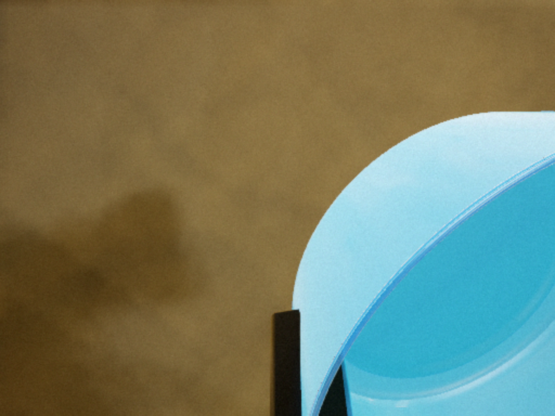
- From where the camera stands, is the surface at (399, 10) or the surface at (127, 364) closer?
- The surface at (399, 10).
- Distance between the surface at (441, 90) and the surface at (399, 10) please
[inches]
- 1.5 inches.
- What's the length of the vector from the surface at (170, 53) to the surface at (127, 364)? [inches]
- 5.6 inches.
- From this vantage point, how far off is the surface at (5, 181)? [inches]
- 6.7 inches.
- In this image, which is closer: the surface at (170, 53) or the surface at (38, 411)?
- The surface at (170, 53).
